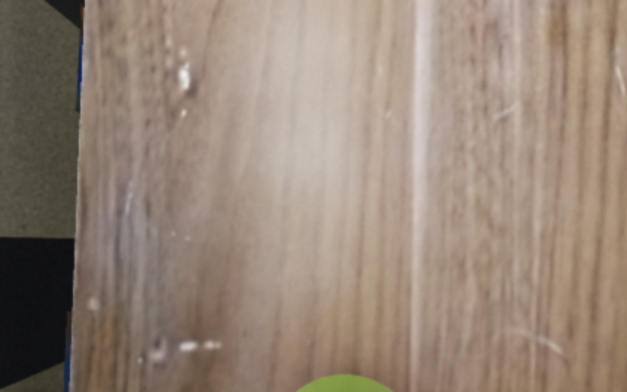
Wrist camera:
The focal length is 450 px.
Operator: The surface at (11, 85) or the surface at (478, 242): which one is farther away from the camera?
Robot: the surface at (11, 85)
Operator: Estimate the distance between the camera and the surface at (115, 72).
Robot: approx. 15.0 centimeters
Operator: Tell me the distance between the camera and the surface at (449, 245).
Robot: approx. 13.8 centimeters
Operator: how much further is the surface at (48, 109) than the surface at (493, 45) from the cam
Robot: approx. 92.7 centimeters
